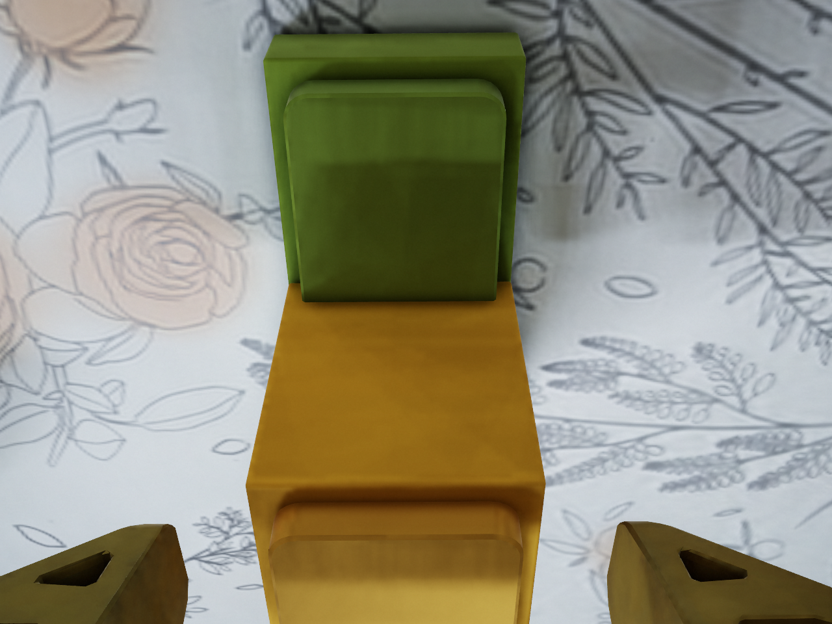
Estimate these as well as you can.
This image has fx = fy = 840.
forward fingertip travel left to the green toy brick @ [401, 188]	27 mm.
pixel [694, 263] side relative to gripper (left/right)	Right.
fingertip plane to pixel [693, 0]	42 mm.
